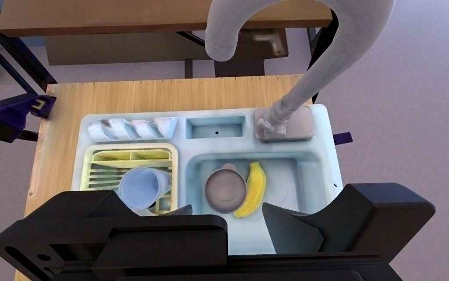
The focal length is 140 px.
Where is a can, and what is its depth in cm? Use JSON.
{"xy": [231, 185], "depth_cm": 21.8}
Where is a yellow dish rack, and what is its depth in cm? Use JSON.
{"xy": [147, 160], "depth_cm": 20.7}
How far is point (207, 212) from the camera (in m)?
0.256
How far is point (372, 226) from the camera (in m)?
0.046
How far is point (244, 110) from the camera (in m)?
0.228
